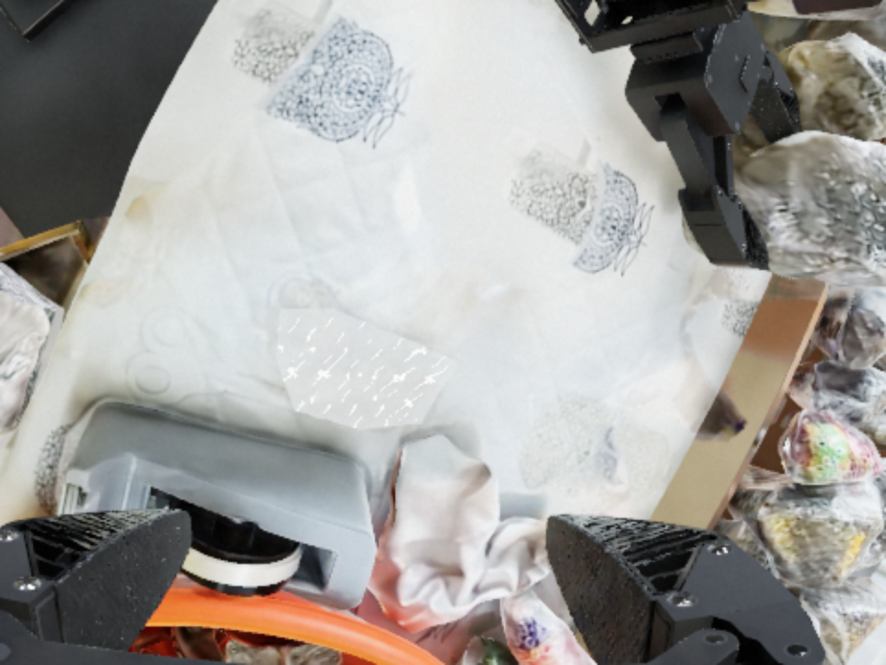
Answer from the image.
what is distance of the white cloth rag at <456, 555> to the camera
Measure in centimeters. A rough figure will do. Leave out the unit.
42
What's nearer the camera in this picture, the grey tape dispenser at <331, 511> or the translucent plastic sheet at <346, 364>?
grey tape dispenser
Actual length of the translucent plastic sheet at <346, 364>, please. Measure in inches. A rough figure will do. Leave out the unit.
4
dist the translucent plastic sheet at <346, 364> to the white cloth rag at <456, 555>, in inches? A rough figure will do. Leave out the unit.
6
